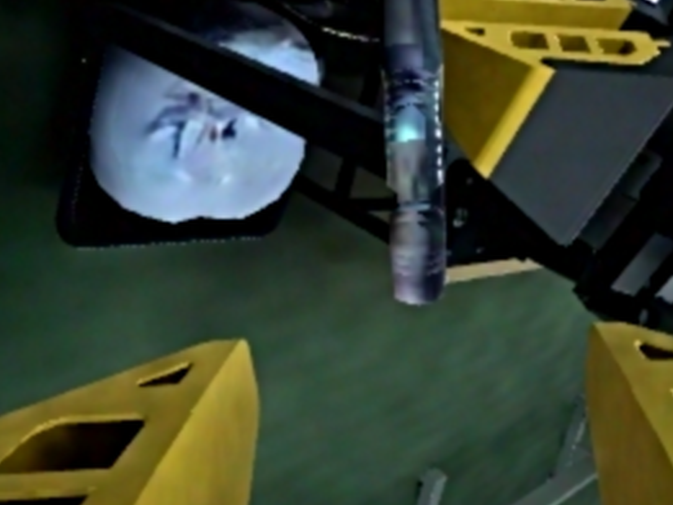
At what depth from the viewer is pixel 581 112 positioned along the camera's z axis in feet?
0.532

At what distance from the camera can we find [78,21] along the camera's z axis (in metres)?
0.953

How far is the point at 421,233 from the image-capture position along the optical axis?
0.130m

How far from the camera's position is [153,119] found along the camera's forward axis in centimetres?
99.6

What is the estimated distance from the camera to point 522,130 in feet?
0.552

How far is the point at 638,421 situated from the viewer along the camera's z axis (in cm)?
6.9

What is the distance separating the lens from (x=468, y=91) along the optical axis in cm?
17.2
